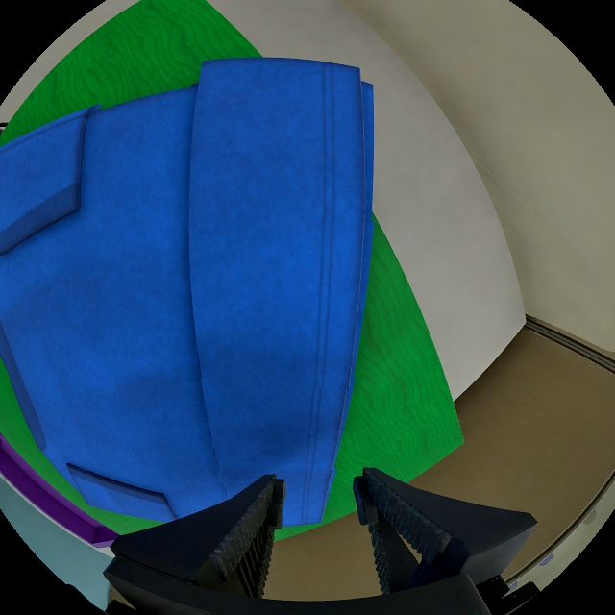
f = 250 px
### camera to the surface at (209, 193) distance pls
Approximately 3.4 inches.

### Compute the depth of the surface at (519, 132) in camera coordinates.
Approximately 5.4 inches.

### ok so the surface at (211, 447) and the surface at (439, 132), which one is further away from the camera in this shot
The surface at (439, 132).

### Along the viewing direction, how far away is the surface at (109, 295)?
Approximately 3.9 inches.

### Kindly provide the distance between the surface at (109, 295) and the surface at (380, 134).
Approximately 9.8 inches.

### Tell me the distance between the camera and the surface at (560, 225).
Approximately 6.3 inches.

